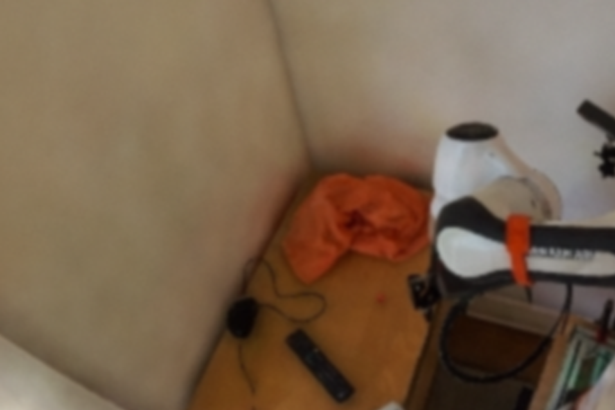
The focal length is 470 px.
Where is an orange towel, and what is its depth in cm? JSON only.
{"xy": [339, 212], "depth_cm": 114.0}
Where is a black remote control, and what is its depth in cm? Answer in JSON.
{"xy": [316, 359], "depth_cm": 104.0}
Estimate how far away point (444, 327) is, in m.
0.533
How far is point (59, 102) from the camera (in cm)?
56.5
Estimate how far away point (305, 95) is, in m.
1.243
